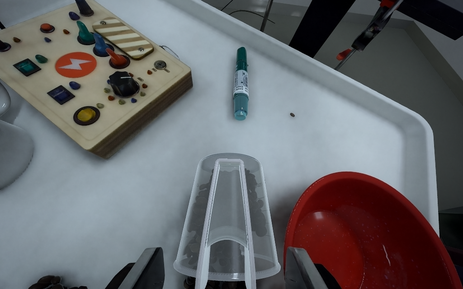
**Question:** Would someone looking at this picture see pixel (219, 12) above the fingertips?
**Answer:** Yes.

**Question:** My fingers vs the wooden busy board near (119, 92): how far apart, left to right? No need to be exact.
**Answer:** It comes to 12 centimetres left.

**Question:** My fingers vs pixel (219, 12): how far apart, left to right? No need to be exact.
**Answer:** It comes to 2 centimetres left.

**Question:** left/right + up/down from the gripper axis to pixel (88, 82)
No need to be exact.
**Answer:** It's 16 centimetres left and 11 centimetres up in the gripper's frame.

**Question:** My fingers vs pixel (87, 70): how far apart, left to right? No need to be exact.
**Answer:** It comes to 16 centimetres left.

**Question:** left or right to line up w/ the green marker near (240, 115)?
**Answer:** Right, I think.

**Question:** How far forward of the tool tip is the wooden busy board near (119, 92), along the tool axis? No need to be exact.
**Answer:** That'd be 11 centimetres.

